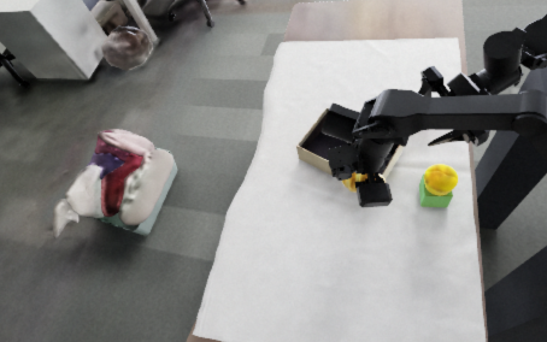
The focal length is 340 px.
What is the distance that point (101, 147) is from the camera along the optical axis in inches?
78.38

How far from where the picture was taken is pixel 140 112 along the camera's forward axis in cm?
237.2

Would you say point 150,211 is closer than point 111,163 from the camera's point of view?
Yes

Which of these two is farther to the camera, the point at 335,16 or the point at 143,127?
the point at 143,127

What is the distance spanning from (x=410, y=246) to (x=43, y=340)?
1.768m

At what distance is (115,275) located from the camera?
174.8 centimetres

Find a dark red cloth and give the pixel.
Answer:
(109,192)

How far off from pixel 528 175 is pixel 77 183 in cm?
204.5

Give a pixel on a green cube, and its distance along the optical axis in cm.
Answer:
(441, 201), 81.3 cm

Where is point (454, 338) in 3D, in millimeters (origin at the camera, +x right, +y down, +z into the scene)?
(362, 335, 694)

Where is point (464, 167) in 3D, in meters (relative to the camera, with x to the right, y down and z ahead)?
(0.487, -0.008, 0.882)

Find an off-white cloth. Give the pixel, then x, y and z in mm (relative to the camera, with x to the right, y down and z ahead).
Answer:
(82, 196), at (-1017, 137, 1804)

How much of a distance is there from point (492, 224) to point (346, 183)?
1059mm

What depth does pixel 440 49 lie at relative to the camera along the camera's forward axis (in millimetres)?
1115

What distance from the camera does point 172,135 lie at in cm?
219.4

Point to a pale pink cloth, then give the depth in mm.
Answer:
(131,146), 1899 mm

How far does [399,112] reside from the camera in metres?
0.528

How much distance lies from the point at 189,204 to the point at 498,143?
1.449m

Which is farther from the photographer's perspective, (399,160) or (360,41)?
(360,41)

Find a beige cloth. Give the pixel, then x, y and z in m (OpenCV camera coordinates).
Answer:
(137, 199), at (-0.681, 0.142, 1.707)

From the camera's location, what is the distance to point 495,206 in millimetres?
1359

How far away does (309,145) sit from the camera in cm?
100.2
